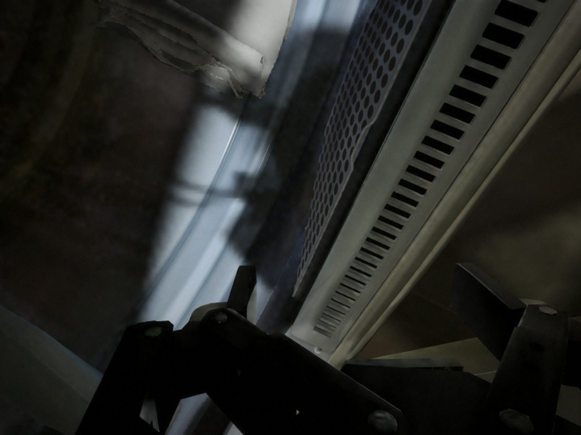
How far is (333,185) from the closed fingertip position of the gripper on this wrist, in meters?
0.10

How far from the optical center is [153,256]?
1.377 ft

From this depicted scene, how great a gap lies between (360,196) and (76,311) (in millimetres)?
335

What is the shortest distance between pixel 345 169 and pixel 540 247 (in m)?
0.59

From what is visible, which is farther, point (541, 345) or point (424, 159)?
point (424, 159)

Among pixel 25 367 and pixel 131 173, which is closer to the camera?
pixel 25 367

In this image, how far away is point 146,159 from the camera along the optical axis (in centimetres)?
44.8

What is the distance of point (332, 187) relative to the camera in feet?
0.83

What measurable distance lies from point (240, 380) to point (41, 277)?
1.245 ft

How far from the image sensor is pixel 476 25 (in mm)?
152

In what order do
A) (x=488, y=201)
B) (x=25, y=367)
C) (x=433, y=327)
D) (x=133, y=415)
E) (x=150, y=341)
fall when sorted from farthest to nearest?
(x=433, y=327), (x=488, y=201), (x=25, y=367), (x=150, y=341), (x=133, y=415)

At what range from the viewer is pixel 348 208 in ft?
0.73

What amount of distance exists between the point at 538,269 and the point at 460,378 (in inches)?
28.28

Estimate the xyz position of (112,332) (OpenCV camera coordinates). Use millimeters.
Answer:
(-184, 119, 377)

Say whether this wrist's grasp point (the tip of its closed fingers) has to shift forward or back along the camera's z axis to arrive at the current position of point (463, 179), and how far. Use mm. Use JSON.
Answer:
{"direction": "forward", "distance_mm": 34}

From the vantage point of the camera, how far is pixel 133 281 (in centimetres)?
40.6

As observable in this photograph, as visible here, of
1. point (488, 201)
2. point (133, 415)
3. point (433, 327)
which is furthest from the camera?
point (433, 327)

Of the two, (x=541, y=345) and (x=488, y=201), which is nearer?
(x=541, y=345)

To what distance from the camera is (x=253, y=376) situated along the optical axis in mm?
88

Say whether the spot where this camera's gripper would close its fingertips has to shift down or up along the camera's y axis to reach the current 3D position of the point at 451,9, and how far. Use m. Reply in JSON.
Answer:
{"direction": "up", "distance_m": 0.111}

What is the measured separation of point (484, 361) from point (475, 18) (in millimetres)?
238

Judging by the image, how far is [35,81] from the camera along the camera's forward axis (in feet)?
1.54

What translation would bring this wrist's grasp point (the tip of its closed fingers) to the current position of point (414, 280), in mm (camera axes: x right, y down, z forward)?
(77, 28, 138)

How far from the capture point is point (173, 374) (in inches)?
4.06

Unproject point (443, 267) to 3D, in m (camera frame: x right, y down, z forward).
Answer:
(0.310, 0.100, 0.739)

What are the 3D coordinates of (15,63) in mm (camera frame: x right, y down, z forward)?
(-359, -202, 477)

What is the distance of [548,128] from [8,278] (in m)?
0.74
